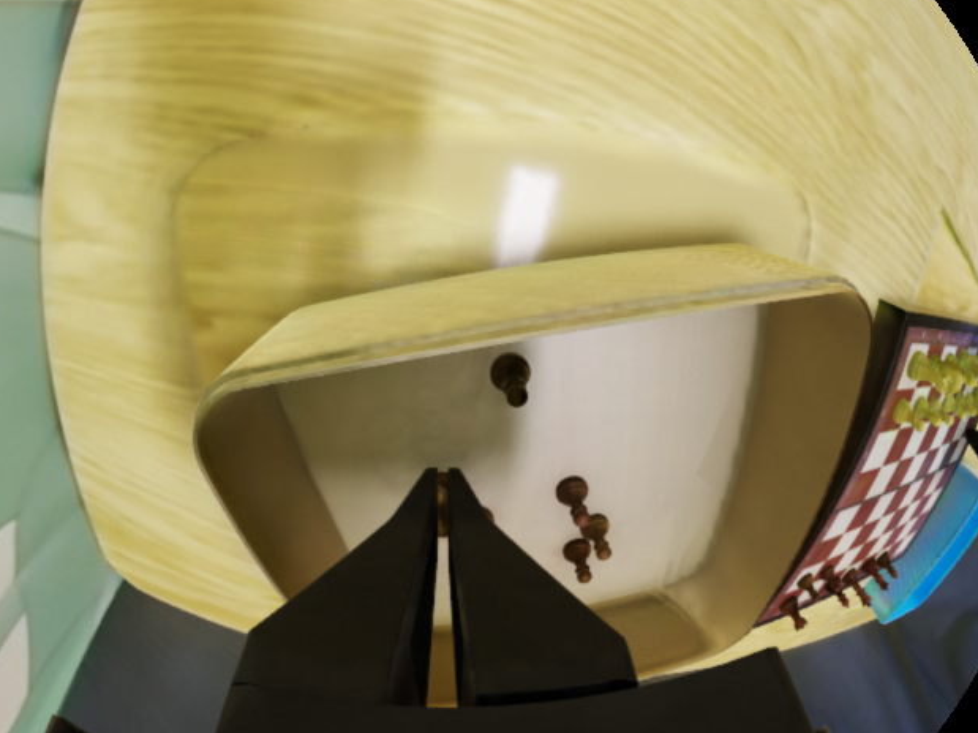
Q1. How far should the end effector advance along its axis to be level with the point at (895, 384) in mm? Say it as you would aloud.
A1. Seventeen millimetres

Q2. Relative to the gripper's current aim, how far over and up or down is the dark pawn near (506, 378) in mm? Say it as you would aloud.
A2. Right by nineteen millimetres, up by twenty-two millimetres

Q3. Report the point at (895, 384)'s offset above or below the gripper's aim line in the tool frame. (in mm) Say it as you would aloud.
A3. Up by nineteen millimetres

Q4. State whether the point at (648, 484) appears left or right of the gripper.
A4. Right

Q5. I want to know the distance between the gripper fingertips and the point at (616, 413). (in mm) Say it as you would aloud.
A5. Seventy millimetres

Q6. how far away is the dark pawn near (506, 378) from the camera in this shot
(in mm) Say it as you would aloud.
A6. One hundred twenty-seven millimetres

